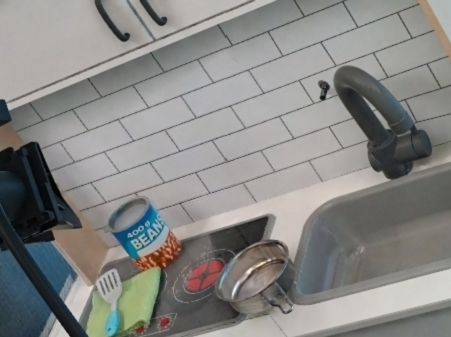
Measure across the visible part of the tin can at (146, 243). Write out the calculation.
Actual span ≈ 6.3 cm
Opposite edges: (130, 256), (169, 227)
Apparent span = sqrt((169 - 130)^2 + (256 - 227)^2) = 49 px
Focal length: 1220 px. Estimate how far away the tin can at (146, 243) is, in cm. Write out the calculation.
Depth = focal length * actual span / apparent span = 1220 * 6.3 / 49 = 156.9 cm
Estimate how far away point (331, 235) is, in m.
1.505
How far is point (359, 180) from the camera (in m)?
1.500
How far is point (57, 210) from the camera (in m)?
1.352
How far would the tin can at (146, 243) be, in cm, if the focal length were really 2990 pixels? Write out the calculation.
Depth = focal length * actual span / apparent span = 2990 * 6.3 / 49 = 384.4 cm
